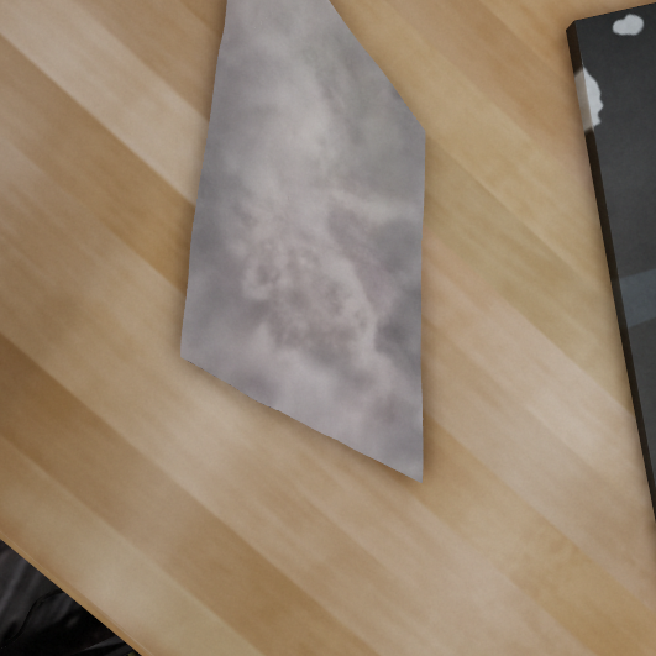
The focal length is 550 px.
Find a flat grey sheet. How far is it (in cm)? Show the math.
Location: (319, 267)
Edges: (195, 212), (423, 214)
Size in pixels = sqrt((423 - 195)**2 + (214 - 212)**2) = 228 px
Actual size ~ 8.0 cm
Depth = focal length * actual size / size in pixels = 550 * 8.0 / 228 = 19.3 cm
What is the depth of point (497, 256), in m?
0.209
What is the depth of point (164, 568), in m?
0.198
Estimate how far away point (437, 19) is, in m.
0.208
